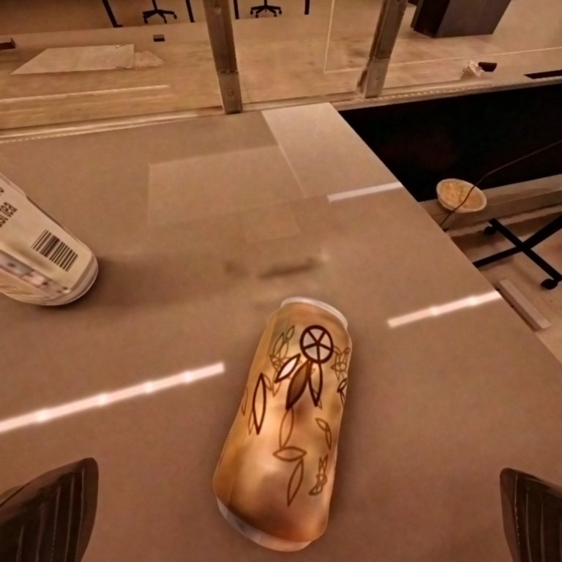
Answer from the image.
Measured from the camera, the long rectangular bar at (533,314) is 110 cm away.
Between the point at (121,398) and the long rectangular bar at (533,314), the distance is 167 cm.
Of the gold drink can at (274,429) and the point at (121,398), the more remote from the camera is the point at (121,398).
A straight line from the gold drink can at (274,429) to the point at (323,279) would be 15 cm long.
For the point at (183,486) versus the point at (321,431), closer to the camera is the point at (321,431).
